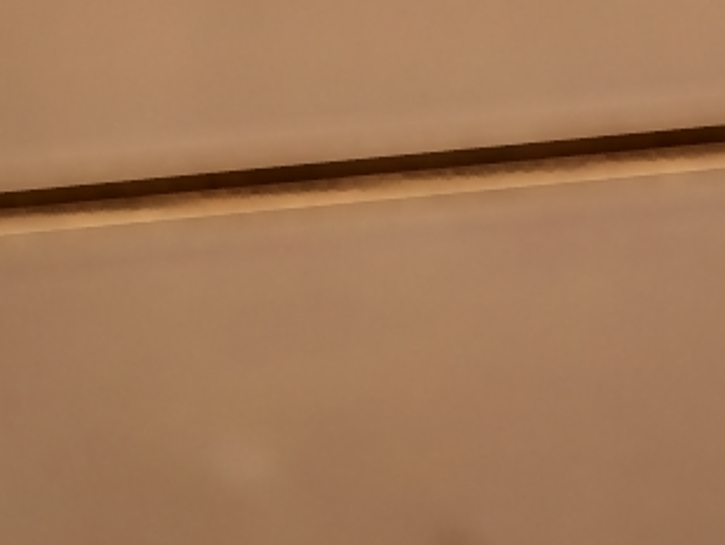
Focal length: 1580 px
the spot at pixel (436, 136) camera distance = 57 mm
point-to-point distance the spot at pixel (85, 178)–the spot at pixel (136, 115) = 3 mm
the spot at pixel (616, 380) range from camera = 60 mm
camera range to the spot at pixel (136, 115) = 57 mm
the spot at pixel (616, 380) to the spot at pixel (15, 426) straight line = 23 mm
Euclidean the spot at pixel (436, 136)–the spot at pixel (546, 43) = 5 mm
